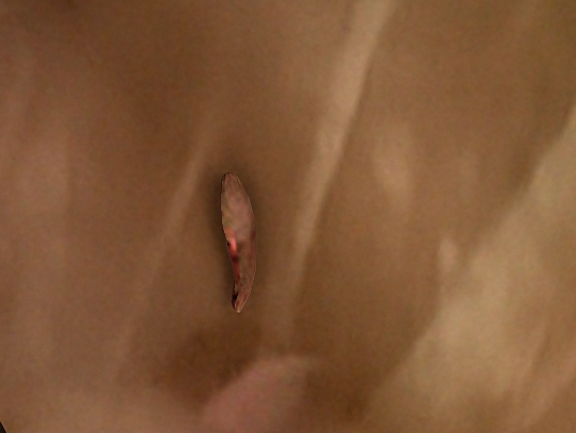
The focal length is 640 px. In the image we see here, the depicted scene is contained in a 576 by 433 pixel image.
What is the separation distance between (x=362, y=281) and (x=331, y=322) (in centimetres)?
1.6

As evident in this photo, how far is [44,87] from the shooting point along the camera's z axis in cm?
17.4

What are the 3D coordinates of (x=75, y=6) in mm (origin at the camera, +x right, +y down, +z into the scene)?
(-57, -56, 170)

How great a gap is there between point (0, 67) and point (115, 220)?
0.170ft

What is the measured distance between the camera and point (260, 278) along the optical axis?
7.57 inches

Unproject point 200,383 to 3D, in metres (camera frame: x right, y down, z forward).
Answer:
(-0.027, 0.051, 0.198)

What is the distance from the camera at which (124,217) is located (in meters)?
0.184

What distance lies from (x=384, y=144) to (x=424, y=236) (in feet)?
0.102

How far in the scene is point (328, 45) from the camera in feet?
0.589

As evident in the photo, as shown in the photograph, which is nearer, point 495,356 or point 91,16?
point 91,16

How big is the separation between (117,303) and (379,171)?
87 millimetres

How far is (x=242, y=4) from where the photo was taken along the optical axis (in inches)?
6.88

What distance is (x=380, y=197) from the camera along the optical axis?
19.1 centimetres

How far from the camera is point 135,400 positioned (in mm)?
197

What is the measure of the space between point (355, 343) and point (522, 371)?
0.056 metres

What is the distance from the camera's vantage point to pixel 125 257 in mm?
187

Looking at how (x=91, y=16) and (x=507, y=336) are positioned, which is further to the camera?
(x=507, y=336)

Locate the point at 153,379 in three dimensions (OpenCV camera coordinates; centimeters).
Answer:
(-4.1, 5.0, 19.6)

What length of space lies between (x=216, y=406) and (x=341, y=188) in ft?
0.256

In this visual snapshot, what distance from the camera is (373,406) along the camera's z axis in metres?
0.206

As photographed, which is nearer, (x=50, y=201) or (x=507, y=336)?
(x=50, y=201)
